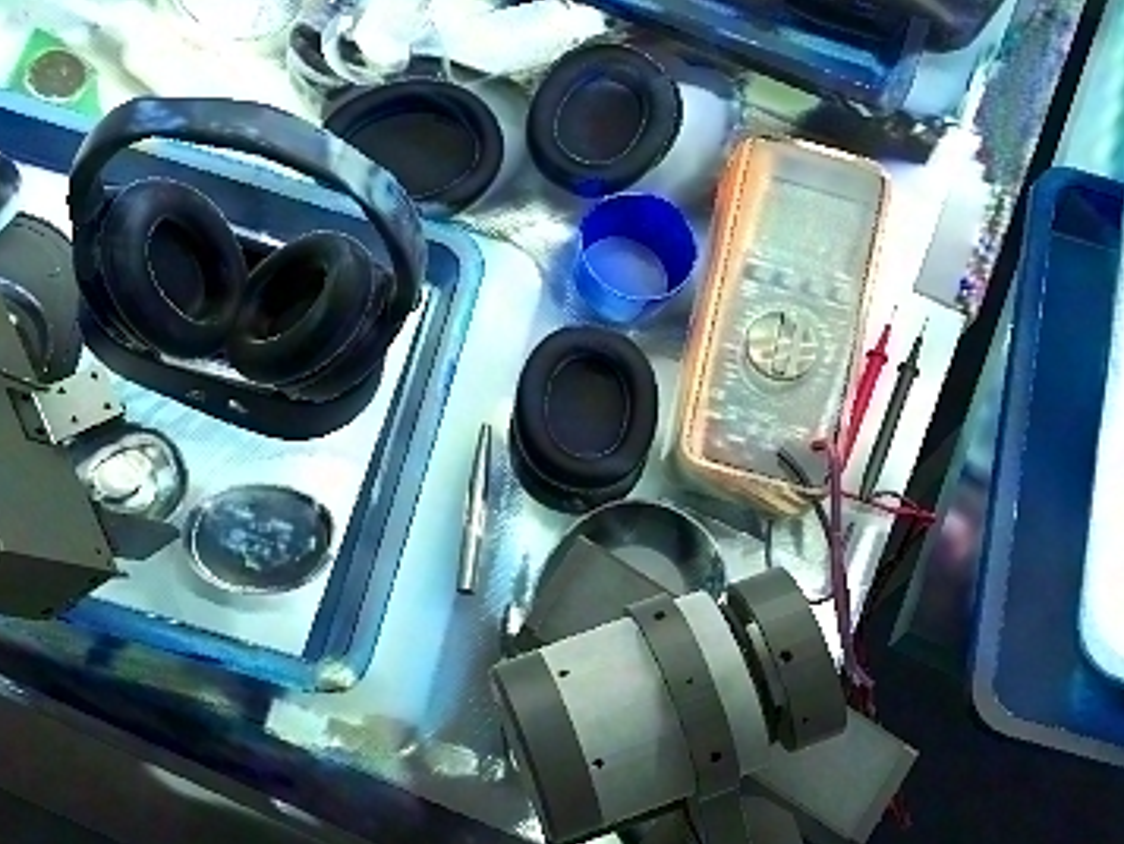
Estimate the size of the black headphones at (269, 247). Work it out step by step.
Physical span ≈ 17.2 cm
Edge pixels: (66, 183), (421, 295)
Span in pixels = sqrt((421 - 66)^2 + (295 - 183)^2) = 372 px
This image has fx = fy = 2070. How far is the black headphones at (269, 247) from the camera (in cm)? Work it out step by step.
Depth = focal length * physical span / span in pixels = 2070 * 17.2 / 372 = 95.7 cm
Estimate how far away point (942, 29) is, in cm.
122.1
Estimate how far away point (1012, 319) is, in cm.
116.9
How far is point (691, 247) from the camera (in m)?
1.13
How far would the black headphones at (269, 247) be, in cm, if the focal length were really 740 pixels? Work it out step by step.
Depth = focal length * physical span / span in pixels = 740 * 17.2 / 372 = 34.2 cm
